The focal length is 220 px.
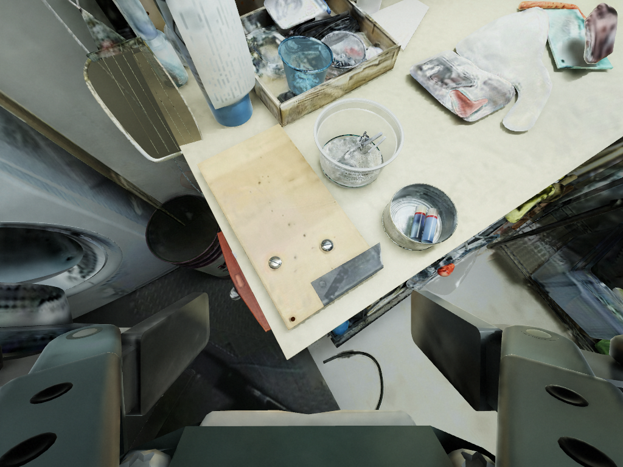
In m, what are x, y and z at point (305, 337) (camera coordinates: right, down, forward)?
(-0.007, 0.125, 0.265)

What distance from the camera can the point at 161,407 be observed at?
925 mm

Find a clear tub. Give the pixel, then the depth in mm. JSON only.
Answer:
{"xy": [358, 136], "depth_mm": 353}

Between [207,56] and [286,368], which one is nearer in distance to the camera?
[207,56]

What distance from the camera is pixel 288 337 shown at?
10.44 inches

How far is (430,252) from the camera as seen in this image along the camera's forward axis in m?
0.301

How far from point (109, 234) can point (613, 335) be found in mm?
1983

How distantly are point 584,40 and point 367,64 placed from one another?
0.444 metres

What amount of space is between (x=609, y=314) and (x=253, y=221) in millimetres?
1461

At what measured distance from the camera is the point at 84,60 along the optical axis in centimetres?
42.1

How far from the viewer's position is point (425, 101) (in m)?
0.388

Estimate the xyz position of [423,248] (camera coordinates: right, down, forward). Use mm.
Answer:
(147, 20, 291)

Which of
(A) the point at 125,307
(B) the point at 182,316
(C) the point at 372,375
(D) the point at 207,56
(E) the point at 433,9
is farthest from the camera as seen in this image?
(A) the point at 125,307

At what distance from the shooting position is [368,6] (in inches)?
17.33

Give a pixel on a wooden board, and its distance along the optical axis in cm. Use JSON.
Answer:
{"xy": [297, 211], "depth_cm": 29.7}

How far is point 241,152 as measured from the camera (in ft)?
1.068

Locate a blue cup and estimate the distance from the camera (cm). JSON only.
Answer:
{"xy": [310, 64], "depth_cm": 37.2}

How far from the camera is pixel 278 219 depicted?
293 mm

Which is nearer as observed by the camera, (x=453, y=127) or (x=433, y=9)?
(x=453, y=127)

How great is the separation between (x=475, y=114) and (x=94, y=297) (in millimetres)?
1469
